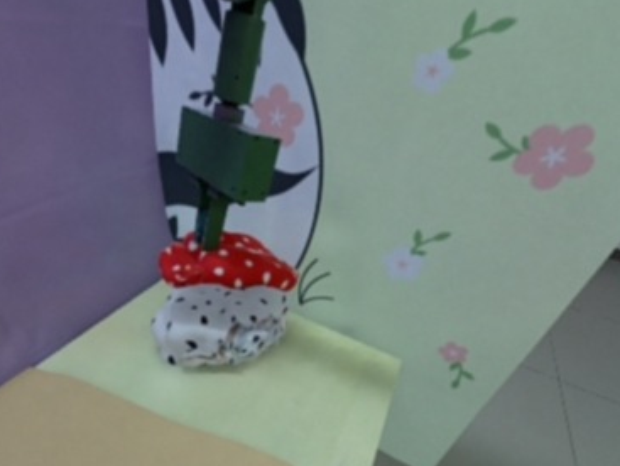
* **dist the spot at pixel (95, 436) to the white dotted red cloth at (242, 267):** 285 mm
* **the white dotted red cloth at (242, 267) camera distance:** 448 mm
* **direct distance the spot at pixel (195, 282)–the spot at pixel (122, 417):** 205 mm
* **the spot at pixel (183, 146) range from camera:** 457 mm
